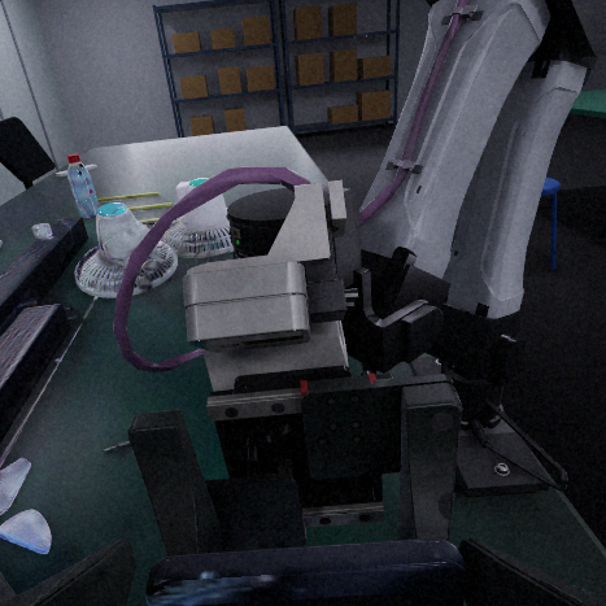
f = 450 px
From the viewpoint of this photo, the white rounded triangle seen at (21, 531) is 17 inches away.
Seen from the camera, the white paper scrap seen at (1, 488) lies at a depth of 18 inches.
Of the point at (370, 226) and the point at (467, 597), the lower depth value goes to the point at (467, 597).
